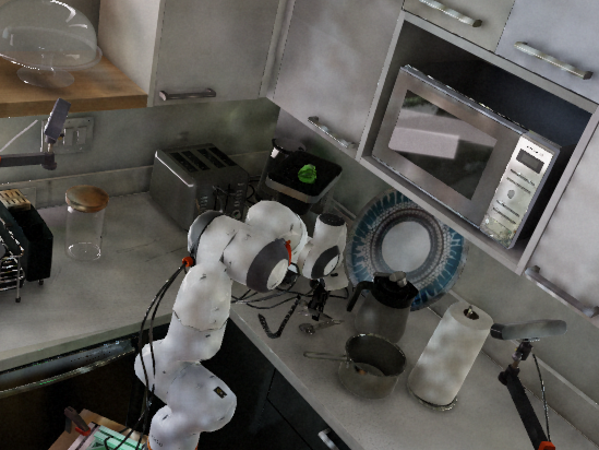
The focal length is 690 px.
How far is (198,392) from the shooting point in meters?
1.40

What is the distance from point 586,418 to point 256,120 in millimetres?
1549

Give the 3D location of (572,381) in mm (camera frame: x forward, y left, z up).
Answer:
(1988, -779, -448)

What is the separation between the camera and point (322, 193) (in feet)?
6.98

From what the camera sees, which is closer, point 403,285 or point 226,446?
point 403,285

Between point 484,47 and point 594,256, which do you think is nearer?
point 594,256

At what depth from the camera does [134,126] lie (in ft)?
7.72

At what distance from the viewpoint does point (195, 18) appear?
6.217 feet

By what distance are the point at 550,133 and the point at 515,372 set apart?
566 mm

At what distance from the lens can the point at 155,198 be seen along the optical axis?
244.8cm

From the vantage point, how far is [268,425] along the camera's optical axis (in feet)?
6.75

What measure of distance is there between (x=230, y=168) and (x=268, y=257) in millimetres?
1120

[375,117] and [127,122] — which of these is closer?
[375,117]

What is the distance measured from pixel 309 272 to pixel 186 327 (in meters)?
0.46

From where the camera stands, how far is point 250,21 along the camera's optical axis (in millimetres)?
2018

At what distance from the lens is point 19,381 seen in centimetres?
176.0

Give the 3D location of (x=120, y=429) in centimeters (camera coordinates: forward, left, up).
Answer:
(179.6, 47.1, -53.9)

